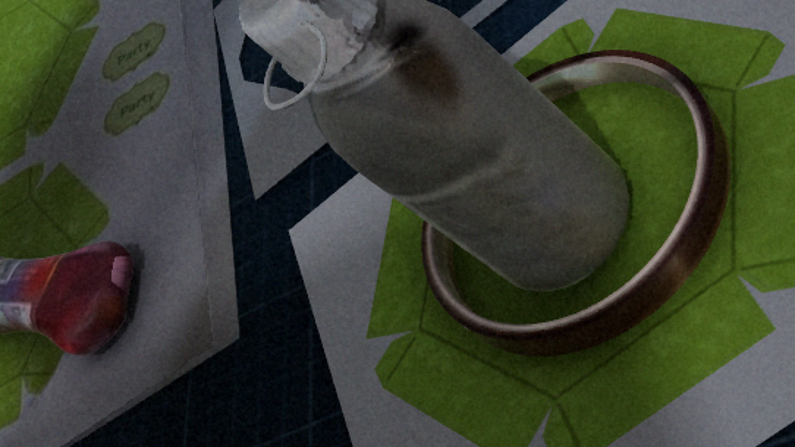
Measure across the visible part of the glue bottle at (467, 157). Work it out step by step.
Real size ≈ 4.1 cm
Edges: (423, 219), (526, 77)
Apparent size = √((526 − 423)² + (219 − 77)²) = 175 px
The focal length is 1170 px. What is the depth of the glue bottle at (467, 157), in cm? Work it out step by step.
Distance from the camera = focal length × real size / apparent size = 1170 × 4.1 / 175 = 27.4 cm
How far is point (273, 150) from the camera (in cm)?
41.1
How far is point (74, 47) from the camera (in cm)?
54.0
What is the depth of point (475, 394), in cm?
29.8
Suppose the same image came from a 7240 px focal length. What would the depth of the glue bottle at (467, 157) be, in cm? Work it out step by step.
Distance from the camera = focal length × real size / apparent size = 7240 × 4.1 / 175 = 169.6 cm
